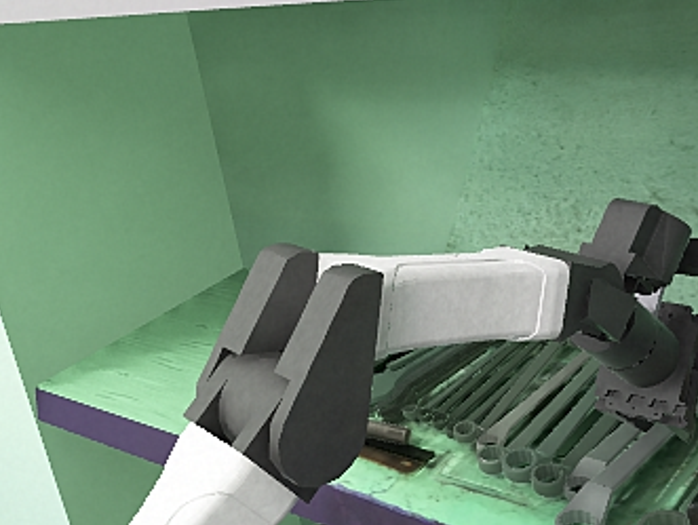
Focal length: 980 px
1. Estimate the distance from the camera to point x=359, y=376. (in millimeters)
551mm
2. What distance separates point x=397, y=262 from the camera (millimeters)?
601mm
3. Could you estimate how far the ring spanner at x=599, y=488 is from the camera (millimeters)?
811mm
4. What distance is point x=321, y=443 from the camera at (millimeters)?
543mm
5. From the camera, how far is point x=513, y=477 (millimeters)?
873mm
6. Tell me the distance from the viewpoint to point x=692, y=370. (in millimeters)
816mm
7. Looking at this photo, what's the depth of point x=292, y=258 (millimeters)?
581mm
